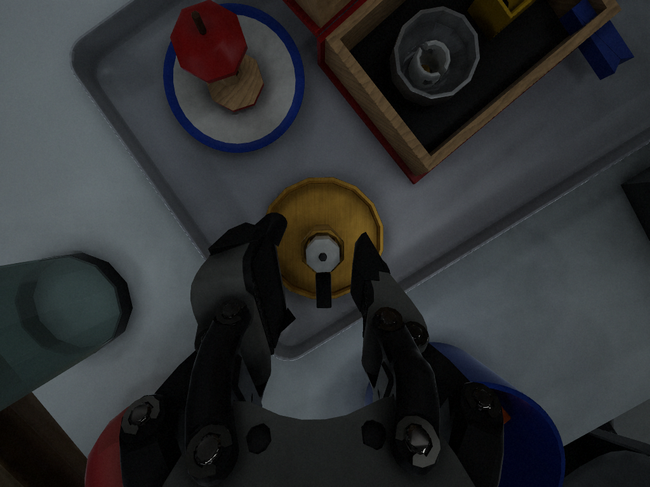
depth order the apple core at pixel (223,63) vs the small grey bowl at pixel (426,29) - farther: The small grey bowl
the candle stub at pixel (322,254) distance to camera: 12.3 cm
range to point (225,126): 19.6 cm
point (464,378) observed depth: 8.3 cm
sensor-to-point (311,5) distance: 15.6 cm
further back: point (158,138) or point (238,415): Point (158,138)
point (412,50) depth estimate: 18.9 cm
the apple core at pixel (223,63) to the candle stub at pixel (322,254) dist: 11.6 cm
